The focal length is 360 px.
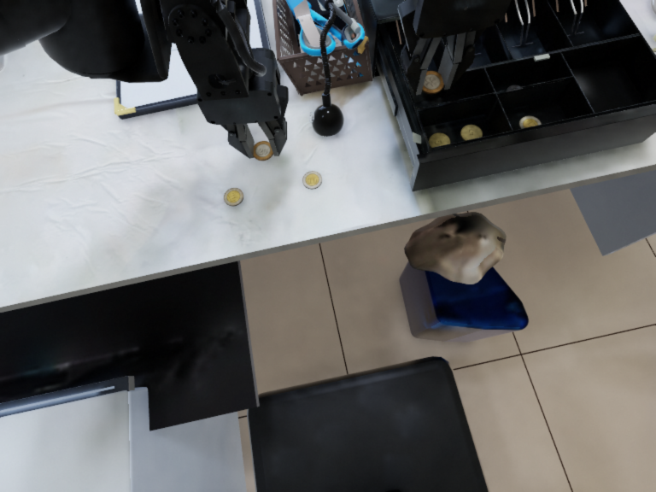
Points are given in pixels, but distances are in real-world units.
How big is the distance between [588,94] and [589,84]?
0.016 metres

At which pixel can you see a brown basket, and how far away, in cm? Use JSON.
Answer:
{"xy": [300, 81], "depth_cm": 50.9}

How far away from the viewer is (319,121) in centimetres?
49.0

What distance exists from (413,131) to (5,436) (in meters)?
0.810

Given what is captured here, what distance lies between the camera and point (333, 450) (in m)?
0.917

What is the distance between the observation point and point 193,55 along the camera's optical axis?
0.914 feet

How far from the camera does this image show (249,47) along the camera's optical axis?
1.047ft

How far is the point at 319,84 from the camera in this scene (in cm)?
53.5

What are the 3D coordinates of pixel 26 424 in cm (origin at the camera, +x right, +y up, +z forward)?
(-51.1, -30.2, 61.3)

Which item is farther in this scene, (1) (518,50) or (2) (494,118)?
(1) (518,50)

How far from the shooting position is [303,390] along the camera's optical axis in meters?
0.975

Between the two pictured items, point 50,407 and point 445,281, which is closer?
point 50,407

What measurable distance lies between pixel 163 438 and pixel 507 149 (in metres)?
0.764

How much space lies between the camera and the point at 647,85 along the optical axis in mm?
448

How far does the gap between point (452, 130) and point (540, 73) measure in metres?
0.144

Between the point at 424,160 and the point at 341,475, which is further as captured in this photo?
the point at 341,475

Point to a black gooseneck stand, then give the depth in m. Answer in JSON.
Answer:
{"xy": [325, 124], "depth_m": 0.489}

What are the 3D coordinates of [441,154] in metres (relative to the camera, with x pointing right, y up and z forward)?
(0.126, 0.102, 0.402)

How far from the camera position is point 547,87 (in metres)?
0.438
